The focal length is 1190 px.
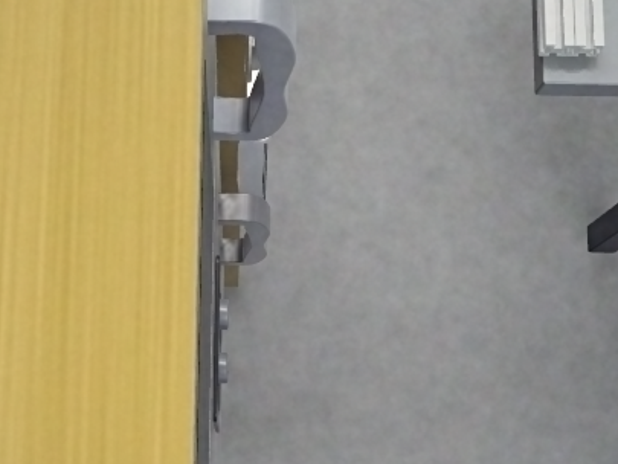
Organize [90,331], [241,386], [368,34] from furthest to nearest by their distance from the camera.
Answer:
[368,34] → [241,386] → [90,331]

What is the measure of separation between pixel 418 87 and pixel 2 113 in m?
1.165

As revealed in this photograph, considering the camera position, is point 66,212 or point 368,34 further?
point 368,34

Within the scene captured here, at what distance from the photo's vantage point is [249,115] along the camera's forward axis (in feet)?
2.063

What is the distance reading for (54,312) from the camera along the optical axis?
38.3 centimetres

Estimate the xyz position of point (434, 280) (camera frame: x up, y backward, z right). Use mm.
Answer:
(-60, -1474, 154)

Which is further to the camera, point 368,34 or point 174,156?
point 368,34

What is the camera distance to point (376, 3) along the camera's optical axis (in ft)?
5.079

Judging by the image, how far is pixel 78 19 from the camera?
405mm

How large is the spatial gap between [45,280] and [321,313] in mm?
1079

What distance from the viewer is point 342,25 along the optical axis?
1539 millimetres

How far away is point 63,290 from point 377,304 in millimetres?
1093

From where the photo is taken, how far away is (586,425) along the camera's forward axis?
1447 millimetres

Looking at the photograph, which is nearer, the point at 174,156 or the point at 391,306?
the point at 174,156

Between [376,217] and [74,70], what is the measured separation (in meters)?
1.098

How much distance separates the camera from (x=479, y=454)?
4.695 feet

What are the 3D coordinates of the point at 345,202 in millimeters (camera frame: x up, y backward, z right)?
(37, -1488, 45)

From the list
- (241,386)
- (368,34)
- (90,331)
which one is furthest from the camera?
(368,34)

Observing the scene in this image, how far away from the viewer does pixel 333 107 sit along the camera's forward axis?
1.514 m

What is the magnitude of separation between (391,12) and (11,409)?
123.6 centimetres

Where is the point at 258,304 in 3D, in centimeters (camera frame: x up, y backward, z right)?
(-8.9, -145.3, -6.2)

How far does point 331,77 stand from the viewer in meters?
1.523

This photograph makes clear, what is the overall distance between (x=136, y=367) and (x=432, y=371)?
1.095 m
